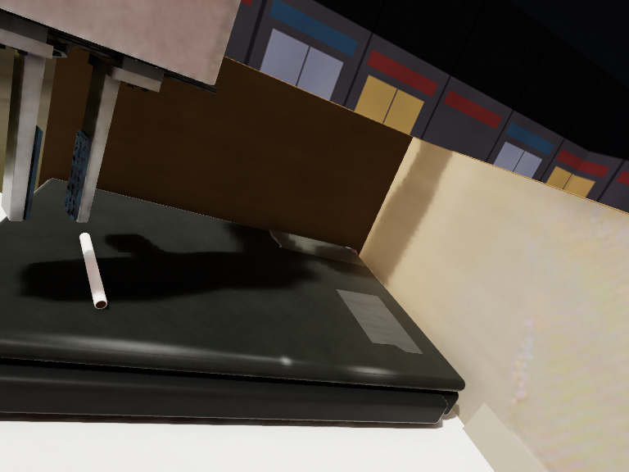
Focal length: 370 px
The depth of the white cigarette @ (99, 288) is 231 mm.
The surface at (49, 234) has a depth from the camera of 276 mm.
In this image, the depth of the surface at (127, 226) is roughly 333 mm.
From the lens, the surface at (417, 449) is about 275 mm away.
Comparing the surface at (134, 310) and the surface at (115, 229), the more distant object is the surface at (115, 229).
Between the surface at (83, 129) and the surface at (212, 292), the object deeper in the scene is the surface at (212, 292).
